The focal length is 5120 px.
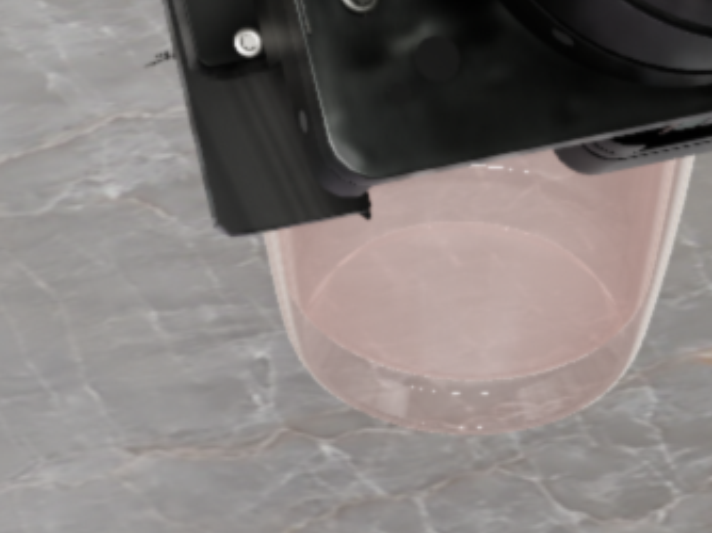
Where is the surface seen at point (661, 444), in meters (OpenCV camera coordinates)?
(0.058, 0.033, 0.964)

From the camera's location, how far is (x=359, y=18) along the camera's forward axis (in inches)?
25.74

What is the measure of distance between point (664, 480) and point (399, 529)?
0.05 metres

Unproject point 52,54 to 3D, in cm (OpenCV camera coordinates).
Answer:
(-6.3, -4.4, 106.4)

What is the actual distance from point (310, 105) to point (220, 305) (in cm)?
34.4

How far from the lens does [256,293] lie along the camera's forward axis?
3.280 feet

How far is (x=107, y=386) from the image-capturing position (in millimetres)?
976

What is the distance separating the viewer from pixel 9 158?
103.4 centimetres

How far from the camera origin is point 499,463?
3.146 ft

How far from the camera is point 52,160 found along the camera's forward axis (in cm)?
103.4

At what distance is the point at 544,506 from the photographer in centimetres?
94.9

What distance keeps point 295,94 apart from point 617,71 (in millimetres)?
42

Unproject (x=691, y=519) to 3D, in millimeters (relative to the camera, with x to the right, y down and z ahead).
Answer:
(62, 47, 947)

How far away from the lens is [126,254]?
100.9 cm

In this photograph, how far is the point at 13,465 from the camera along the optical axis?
95.6cm

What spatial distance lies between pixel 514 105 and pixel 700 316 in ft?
1.13
